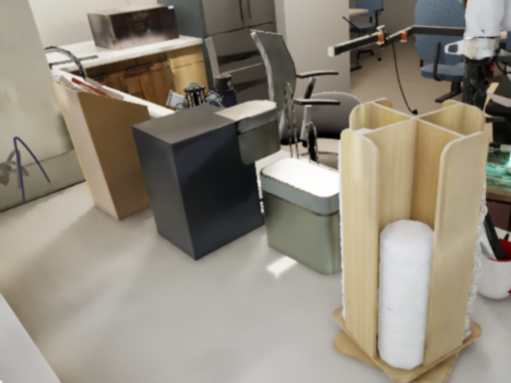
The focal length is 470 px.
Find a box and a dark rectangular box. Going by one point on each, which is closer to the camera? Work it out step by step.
Box: at (110, 158), depth ~ 135.3 cm
Dark rectangular box: at (205, 154), depth ~ 115.0 cm
Compare the depths: 115.0 < 135.3
Answer: dark rectangular box
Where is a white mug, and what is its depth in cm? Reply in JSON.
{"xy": [499, 286], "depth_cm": 102.3}
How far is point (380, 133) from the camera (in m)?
0.723
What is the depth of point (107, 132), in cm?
132.3
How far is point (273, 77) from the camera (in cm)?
280.2
